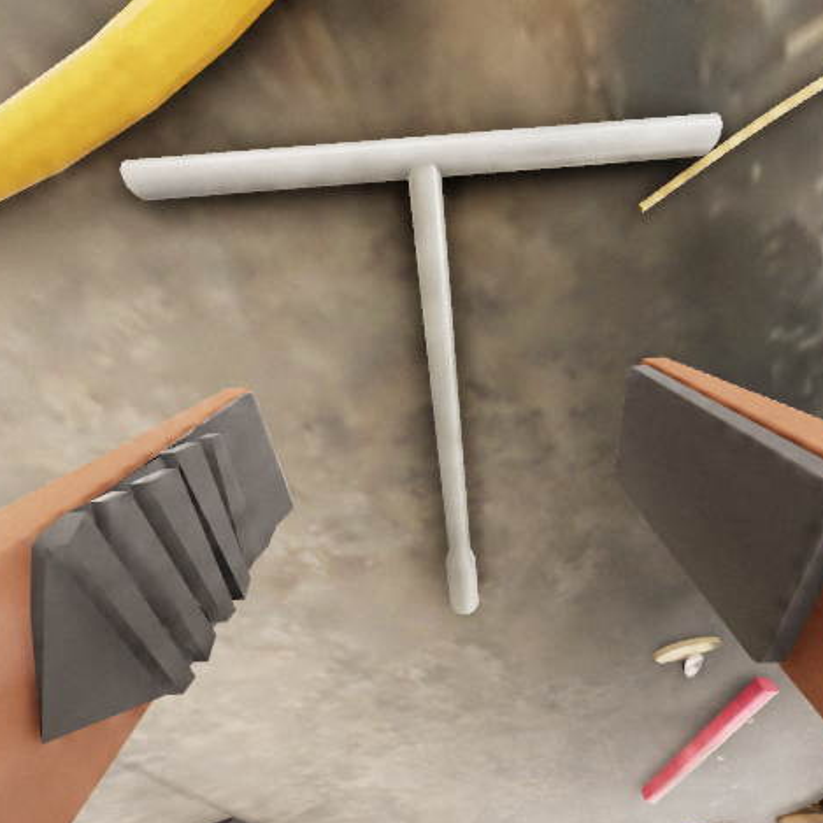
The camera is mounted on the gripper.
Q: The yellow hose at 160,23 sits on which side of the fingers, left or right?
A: left
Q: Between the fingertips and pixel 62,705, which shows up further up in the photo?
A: the fingertips
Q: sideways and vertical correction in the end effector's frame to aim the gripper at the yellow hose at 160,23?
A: 0.069 m left, then 0.086 m up
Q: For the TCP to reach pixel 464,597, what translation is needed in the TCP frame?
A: 0.006 m right, then 0.121 m down, then 0.054 m forward
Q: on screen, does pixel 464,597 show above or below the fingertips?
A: below
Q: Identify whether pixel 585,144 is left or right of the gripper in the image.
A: right
